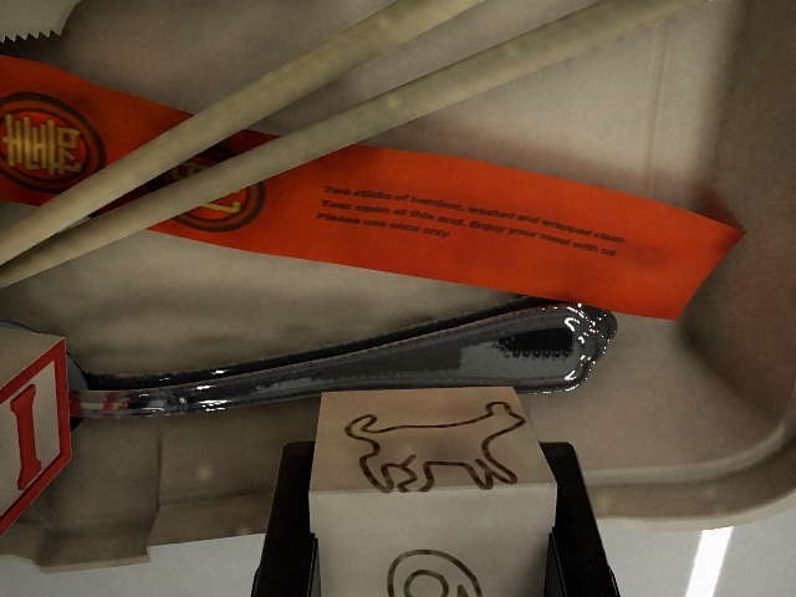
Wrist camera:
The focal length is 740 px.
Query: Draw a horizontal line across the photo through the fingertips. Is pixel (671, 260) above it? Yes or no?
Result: Yes.
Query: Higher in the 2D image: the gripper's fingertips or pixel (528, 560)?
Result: The gripper's fingertips are higher in the 2D image.
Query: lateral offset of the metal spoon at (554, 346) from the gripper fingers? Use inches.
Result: Approximately 1.1 inches to the right.
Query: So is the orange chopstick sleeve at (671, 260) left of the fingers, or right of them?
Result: For the orange chopstick sleeve at (671, 260), it's right.
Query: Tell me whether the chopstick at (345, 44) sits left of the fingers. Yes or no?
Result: Yes
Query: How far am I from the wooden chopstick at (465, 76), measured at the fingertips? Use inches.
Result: Something like 2.3 inches.
